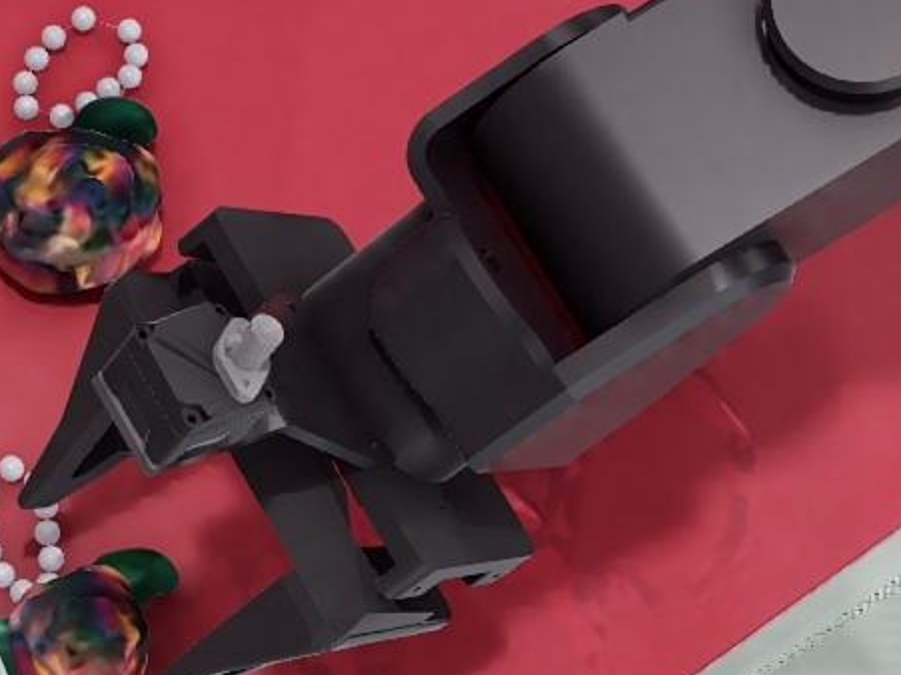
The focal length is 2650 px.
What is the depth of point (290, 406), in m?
0.587
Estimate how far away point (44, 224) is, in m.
0.722
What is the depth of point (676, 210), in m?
0.574
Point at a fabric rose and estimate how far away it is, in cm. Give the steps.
Location: (46, 210)
Endpoints: (46, 129), (157, 243)
Apparent span = √((157 - 46)² + (243 - 129)²) = 159 px
True span ≈ 4.4 cm
Depth = focal length × true span / apparent span = 2650 × 4.4 / 159 = 73.3 cm
